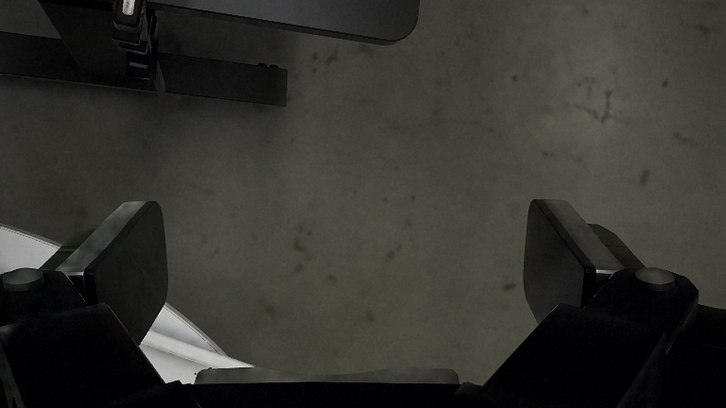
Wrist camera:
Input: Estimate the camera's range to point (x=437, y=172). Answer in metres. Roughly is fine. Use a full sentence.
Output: Judging by eye, point (x=437, y=172) is 1.5 m from the camera.
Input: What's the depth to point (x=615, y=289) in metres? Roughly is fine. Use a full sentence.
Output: The z-distance from the camera to point (x=615, y=289) is 0.1 m.
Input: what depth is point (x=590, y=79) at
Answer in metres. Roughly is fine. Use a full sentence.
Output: Along the camera's viewing axis, point (x=590, y=79) is 1.6 m out.
